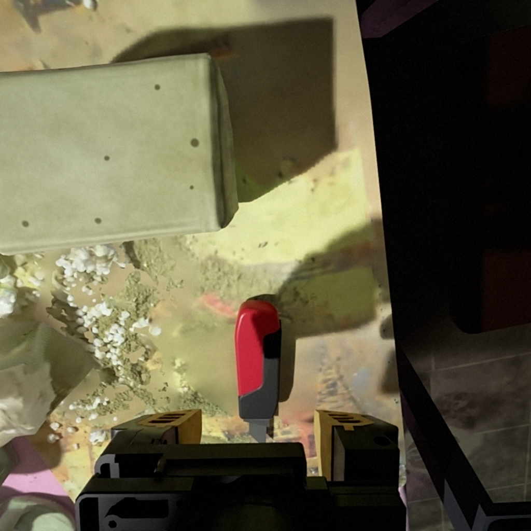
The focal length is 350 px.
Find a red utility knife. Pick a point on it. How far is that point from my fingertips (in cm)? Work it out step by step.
Where the fingertips would meet: pixel (258, 422), depth ≈ 20.3 cm
Red utility knife: pixel (263, 399), depth ≈ 26.1 cm
Ahead = object depth − fingertip depth = 26.1 − 20.3 = 5.8 cm
Right of the fingertips ≈ 0.3 cm
Down from the fingertips ≈ 0.9 cm
Distance = √(ahead² + right² + down²) = √(5.8² + 0.3² + 0.9²) = 5.9 cm
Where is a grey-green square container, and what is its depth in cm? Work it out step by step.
Location: (70, 162)
Edge pixels: (104, 63), (120, 241)
Apparent span = √((120 − 104)² + (241 − 63)²) = 179 px
Physical span ≈ 6.4 cm
Depth = focal length × physical span / apparent span = 350 × 6.4 / 179 = 12.5 cm
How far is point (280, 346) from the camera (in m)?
0.243
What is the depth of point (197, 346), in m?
0.263
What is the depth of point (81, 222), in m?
0.135
